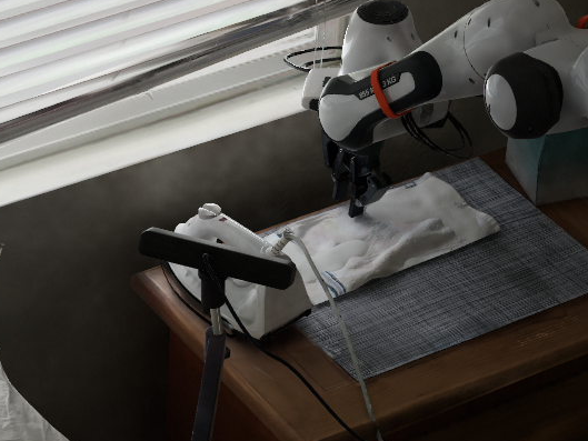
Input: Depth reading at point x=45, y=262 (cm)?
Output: 437 centimeters
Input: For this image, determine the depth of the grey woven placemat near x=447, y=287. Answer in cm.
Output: 437 centimeters
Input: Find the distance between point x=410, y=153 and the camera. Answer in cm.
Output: 466 centimeters
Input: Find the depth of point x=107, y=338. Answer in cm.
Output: 452 centimeters
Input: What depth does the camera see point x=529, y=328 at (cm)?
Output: 431 centimeters
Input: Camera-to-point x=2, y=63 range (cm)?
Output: 420 centimeters
